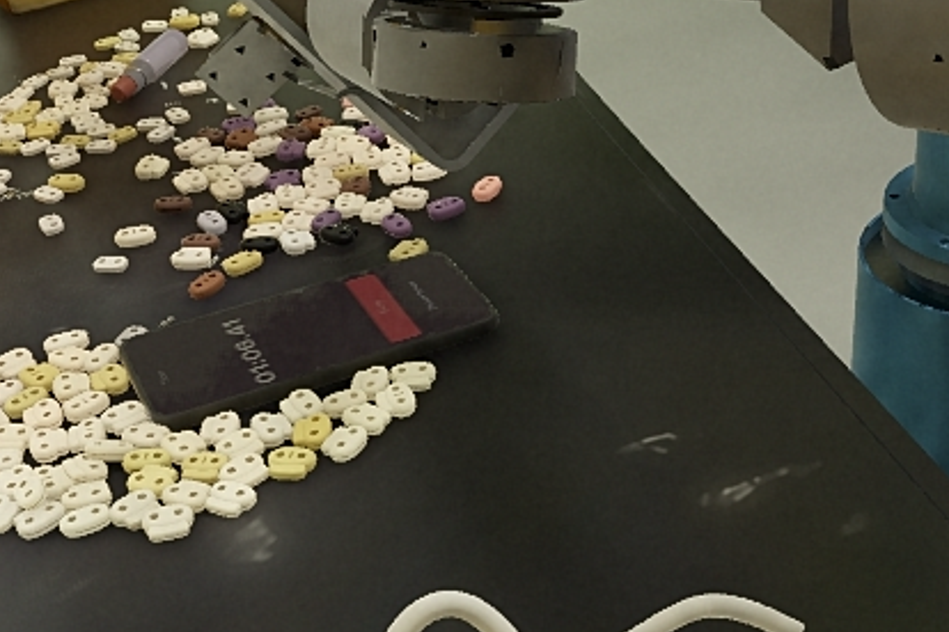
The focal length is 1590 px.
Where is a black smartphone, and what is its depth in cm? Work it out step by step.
Position in the image: (207, 360)
Edges: (134, 389), (478, 290)
Size in pixels = √((478 − 134)² + (389 − 290)²) = 358 px
True size ≈ 16.2 cm
Depth = focal length × true size ÷ size in pixels = 1590 × 16.2 ÷ 358 = 71.9 cm
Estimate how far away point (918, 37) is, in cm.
32.0
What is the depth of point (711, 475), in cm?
63.9
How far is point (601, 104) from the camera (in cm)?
93.2
